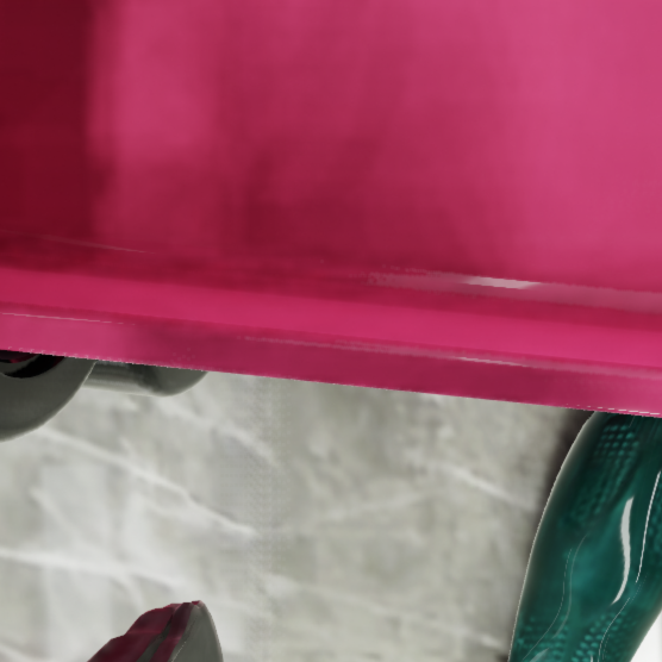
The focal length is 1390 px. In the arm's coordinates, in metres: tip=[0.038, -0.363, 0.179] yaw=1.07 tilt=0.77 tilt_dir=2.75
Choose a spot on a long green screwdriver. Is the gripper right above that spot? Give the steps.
Long green screwdriver: pixel (653, 466)
Spot straight below the gripper: (552, 425)
Gap right in the picture ≈ 0.019 m
Gap up in the picture ≈ -0.004 m
Picture right, in the arm's axes = (cos(yaw), sin(yaw)) = (cos(1.07), sin(1.07)) = (0.480, 0.877)
Picture up, in the arm's axes = (-sin(yaw), cos(yaw)) = (-0.877, 0.480)
Move = gap right · picture right + gap up · picture up = 0.019 · (0.480, 0.877) + (-0.004) · (-0.877, 0.480) = (0.013, 0.015) m
New position = tip + move = (0.038, -0.363) + (0.013, 0.015) = (0.051, -0.348) m
Length of the move = √(0.013² + 0.015²) = 0.01985 m
Lined up (within 0.02 m)? 0.01985 < 0.02, so yes
